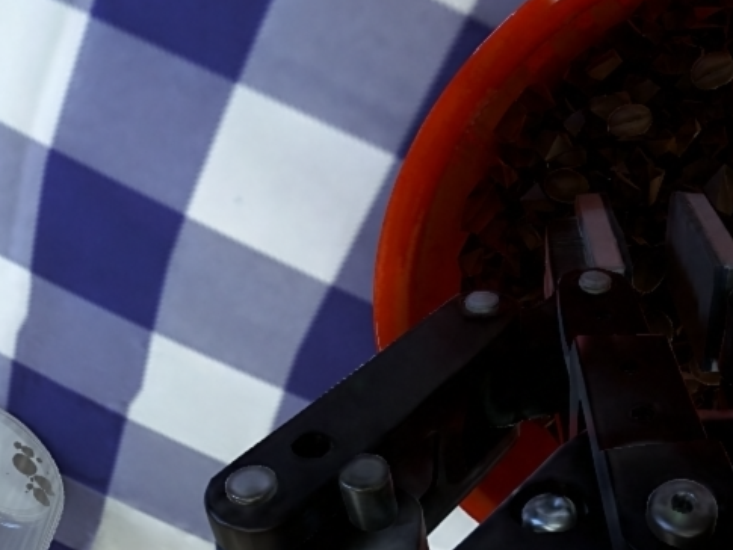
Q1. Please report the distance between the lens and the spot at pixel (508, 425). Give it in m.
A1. About 0.122 meters.

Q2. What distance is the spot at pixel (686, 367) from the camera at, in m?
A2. About 0.181 meters.

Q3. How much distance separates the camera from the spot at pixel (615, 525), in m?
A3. About 0.072 meters.

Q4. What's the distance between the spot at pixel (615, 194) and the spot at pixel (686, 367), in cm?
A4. About 4.8 centimeters.

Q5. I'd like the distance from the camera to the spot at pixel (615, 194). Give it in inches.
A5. About 6.6 inches.

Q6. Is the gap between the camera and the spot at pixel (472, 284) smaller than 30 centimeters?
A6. Yes.

